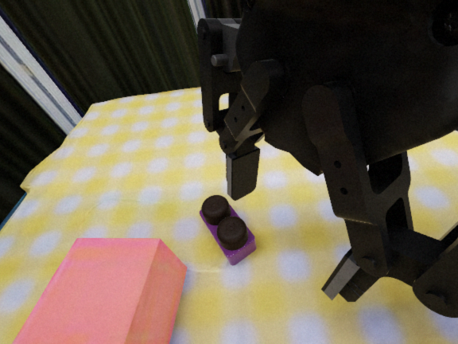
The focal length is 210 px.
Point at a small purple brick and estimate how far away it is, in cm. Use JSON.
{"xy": [226, 239], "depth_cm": 18.8}
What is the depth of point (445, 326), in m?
0.163
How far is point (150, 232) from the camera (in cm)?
24.2
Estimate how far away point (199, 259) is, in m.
0.216
